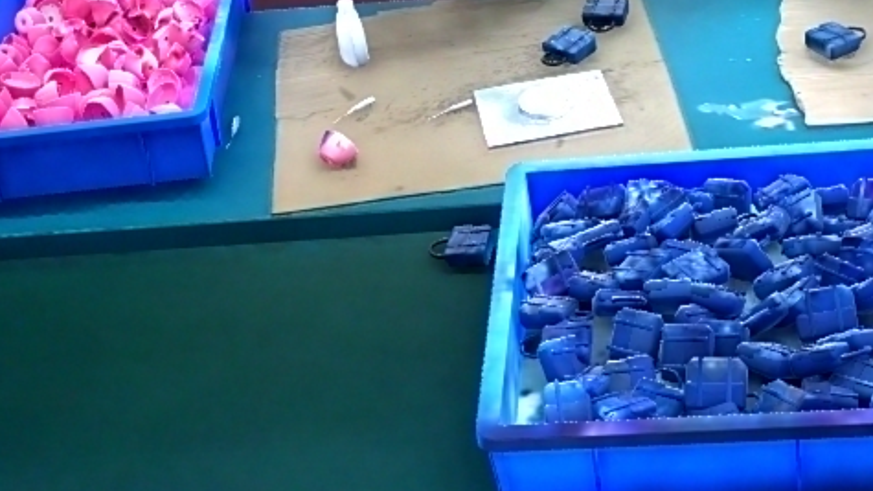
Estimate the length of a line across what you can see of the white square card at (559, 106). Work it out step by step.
Actual span: about 12.0 cm
Endpoints: (481, 120), (611, 97)
Span in the image = sqrt((611 - 481)^2 + (120 - 97)^2) = 132 px
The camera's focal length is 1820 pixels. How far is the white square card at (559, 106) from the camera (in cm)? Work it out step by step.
Depth = focal length * actual span / span in the image = 1820 * 12.0 / 132 = 165.5 cm
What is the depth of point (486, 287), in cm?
147.8
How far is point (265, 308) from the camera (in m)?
1.497
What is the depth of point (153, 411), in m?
1.402
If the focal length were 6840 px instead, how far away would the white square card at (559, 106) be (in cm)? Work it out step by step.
Depth = focal length * actual span / span in the image = 6840 * 12.0 / 132 = 621.8 cm
